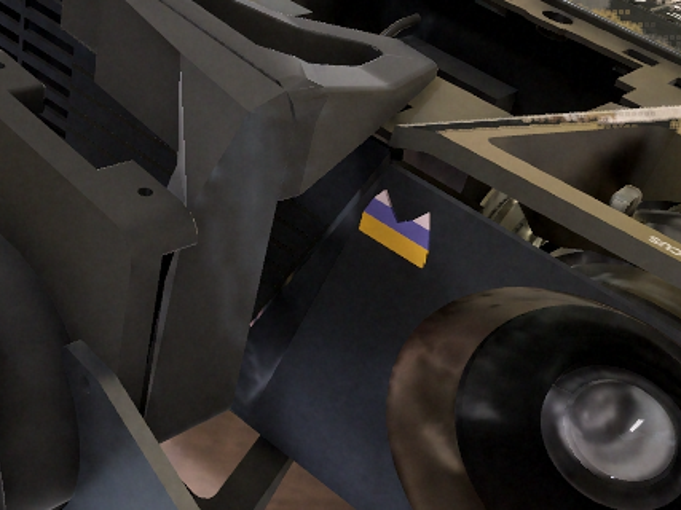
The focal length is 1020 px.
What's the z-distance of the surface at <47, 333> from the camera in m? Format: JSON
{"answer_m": 0.173}
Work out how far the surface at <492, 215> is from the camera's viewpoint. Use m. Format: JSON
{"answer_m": 0.265}
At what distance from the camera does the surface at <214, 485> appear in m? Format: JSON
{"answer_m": 0.354}
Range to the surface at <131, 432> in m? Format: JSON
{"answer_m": 0.163}
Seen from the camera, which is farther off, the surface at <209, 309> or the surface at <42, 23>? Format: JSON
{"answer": "surface at <42, 23>"}
